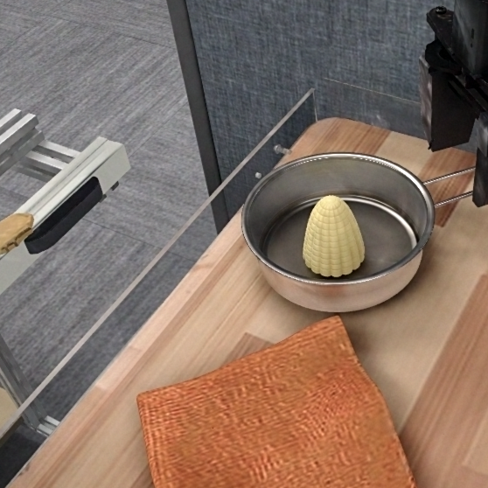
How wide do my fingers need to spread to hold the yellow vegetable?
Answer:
about 1.1 inches
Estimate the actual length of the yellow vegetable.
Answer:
about 1.6 inches
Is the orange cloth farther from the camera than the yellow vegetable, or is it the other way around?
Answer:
the yellow vegetable
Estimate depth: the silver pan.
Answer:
about 16.4 inches
